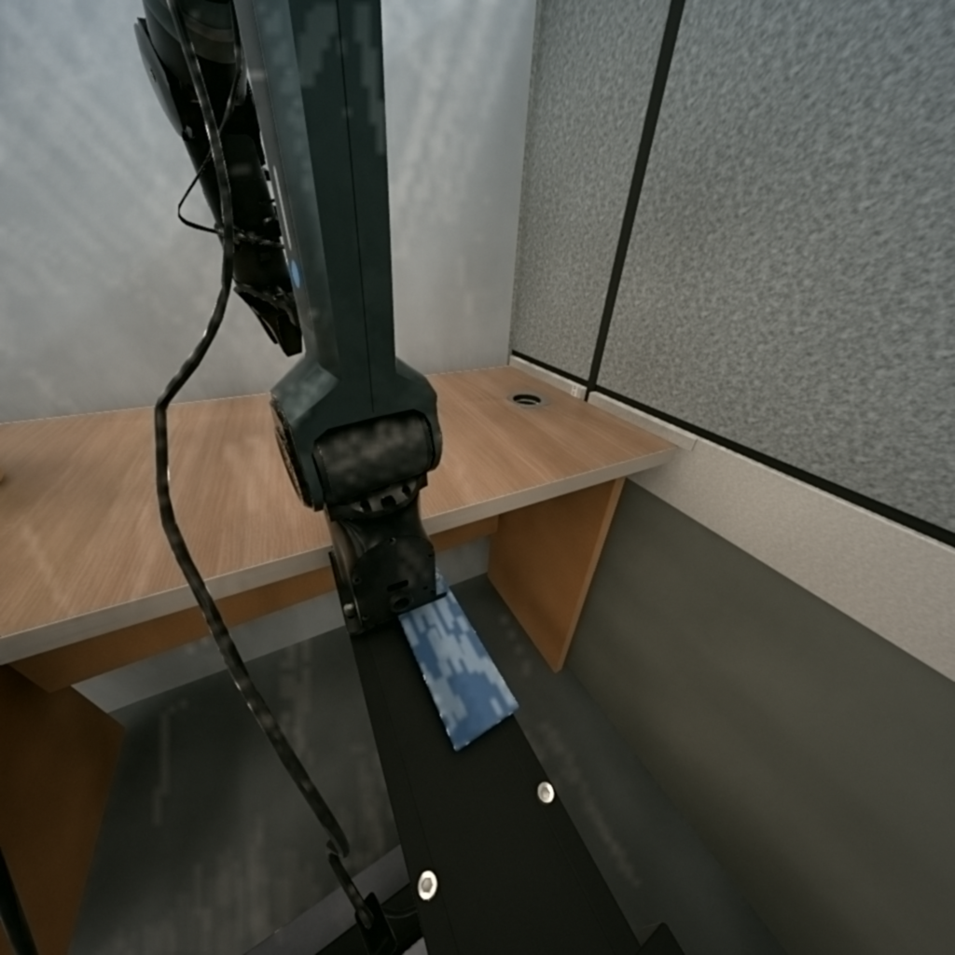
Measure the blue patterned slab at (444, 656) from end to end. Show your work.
Actual size ≈ 9.4 cm
Endpoints: (416, 608), (488, 729)
Size in pixels = √((488 - 416)² + (729 - 608)²) = 141 px
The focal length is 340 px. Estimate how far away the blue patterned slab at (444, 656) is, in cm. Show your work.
Distance from the camera = focal length × actual size / size in pixels = 340 × 9.4 / 141 = 22.7 cm
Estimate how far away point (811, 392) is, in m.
0.375
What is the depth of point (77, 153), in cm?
41.2
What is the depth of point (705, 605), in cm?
54.9
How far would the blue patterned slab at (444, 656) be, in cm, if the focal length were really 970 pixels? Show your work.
Distance from the camera = focal length × actual size / size in pixels = 970 × 9.4 / 141 = 64.7 cm
